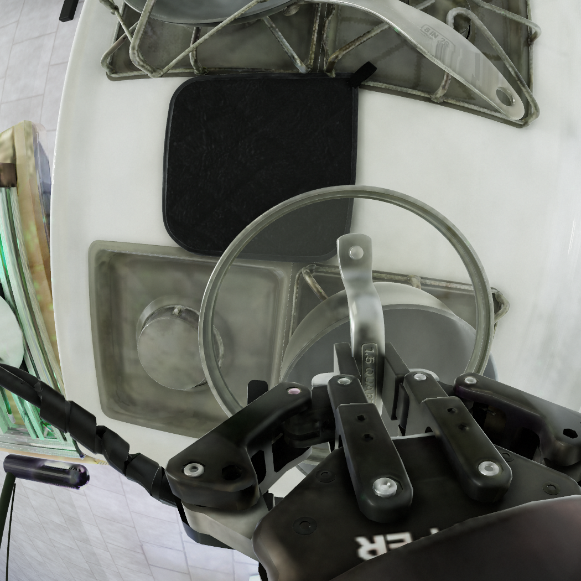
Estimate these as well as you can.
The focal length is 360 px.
Which is the more distant of the grey frying pan located at <451, 55> and the surface at <208, 65>?
A: the surface at <208, 65>
B: the grey frying pan located at <451, 55>

A

Which is the more distant of the burner cap located at <156, 344> and the grate located at <452, 13>?
A: the grate
B: the burner cap

B

Which is the more distant of the surface at <324, 523> and the surface at <528, 377>?
A: the surface at <324, 523>
B: the surface at <528, 377>

B

